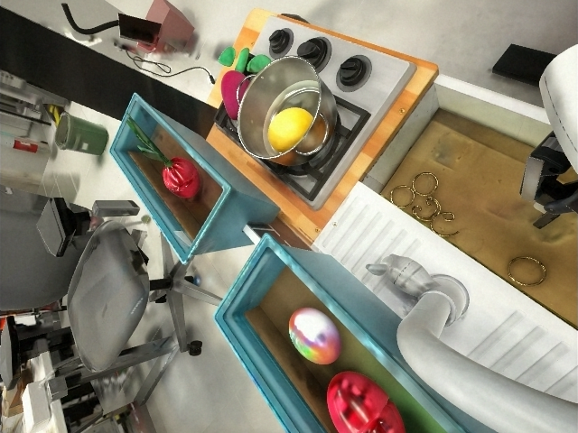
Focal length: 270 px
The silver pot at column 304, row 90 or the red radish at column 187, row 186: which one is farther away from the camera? the silver pot
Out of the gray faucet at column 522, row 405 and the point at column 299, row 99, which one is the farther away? the point at column 299, row 99
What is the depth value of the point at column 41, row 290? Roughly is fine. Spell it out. one hundred four centimetres
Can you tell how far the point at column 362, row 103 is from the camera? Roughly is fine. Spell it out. thirty-five centimetres
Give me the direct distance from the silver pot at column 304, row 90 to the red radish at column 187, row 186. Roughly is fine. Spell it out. twenty-one centimetres
